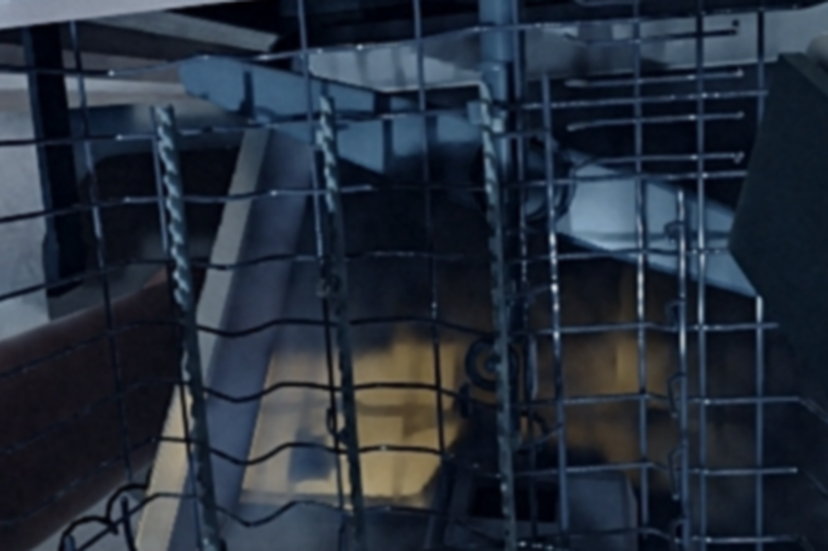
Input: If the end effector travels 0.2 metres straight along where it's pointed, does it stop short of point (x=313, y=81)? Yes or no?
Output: Yes
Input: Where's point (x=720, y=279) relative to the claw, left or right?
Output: right
